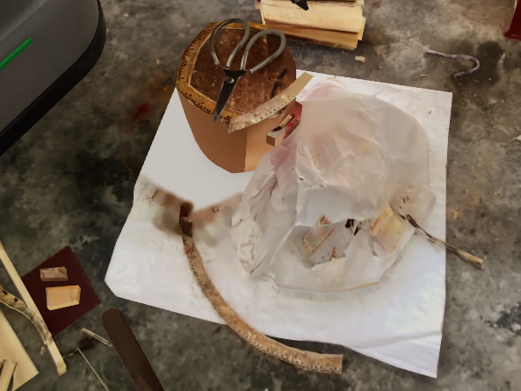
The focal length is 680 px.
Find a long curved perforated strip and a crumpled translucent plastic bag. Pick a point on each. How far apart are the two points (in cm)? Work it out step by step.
Long curved perforated strip: at (264, 344), depth ≈ 101.1 cm
Crumpled translucent plastic bag: at (344, 147), depth ≈ 104.8 cm
Offset in the image plane ≈ 32.4 cm
Depth offset = 104.8 - 101.1 = 3.7 cm
Total distance = sqrt(offset in the image plane^2 + depth offset^2) = sqrt(32.4^2 + 3.7^2) = 32.6 cm
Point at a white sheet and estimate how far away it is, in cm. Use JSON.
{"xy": [404, 328], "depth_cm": 101.1}
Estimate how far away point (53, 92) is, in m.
1.163
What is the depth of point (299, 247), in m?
1.032
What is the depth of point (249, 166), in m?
1.126
